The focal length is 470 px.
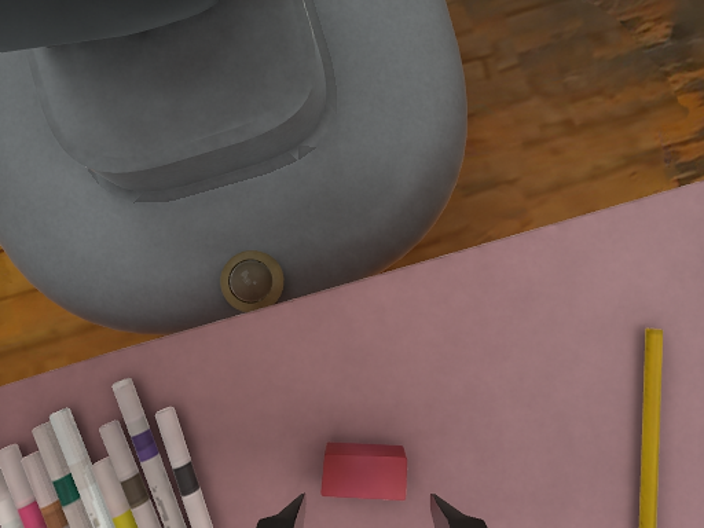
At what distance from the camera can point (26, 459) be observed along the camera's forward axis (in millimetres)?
224

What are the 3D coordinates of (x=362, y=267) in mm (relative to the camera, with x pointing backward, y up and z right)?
(-490, -4, 11)

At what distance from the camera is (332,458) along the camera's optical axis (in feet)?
0.711

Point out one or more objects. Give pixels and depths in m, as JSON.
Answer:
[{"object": "pink eraser", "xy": [382, 462], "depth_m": 0.217}]

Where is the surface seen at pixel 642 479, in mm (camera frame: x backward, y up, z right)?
(-227, -105, 142)

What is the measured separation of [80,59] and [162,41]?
0.233 feet

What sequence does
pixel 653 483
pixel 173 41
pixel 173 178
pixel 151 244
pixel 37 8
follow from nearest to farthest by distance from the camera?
1. pixel 37 8
2. pixel 653 483
3. pixel 173 41
4. pixel 173 178
5. pixel 151 244

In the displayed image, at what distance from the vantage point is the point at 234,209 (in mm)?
465

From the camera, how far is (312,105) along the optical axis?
1.369ft

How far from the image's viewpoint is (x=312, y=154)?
1.523 ft

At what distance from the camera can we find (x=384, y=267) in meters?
0.519

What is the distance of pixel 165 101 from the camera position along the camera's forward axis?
0.392m

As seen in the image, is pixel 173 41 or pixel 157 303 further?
pixel 157 303

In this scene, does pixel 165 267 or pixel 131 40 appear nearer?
pixel 131 40

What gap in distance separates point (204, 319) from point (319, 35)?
31.1 cm

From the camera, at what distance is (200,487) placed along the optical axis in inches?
9.03

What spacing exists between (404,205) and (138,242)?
10.66 inches

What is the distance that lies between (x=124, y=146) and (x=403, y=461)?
1.101ft
